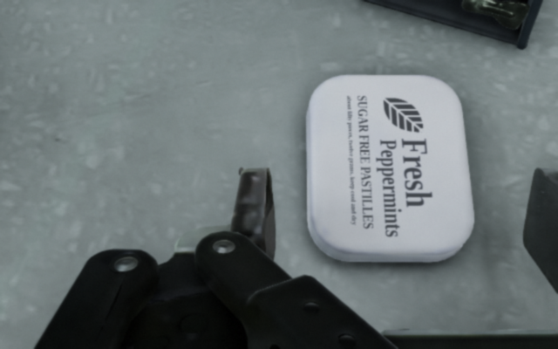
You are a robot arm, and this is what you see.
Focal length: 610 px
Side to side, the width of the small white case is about 2 inches.
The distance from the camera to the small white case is 7 inches.
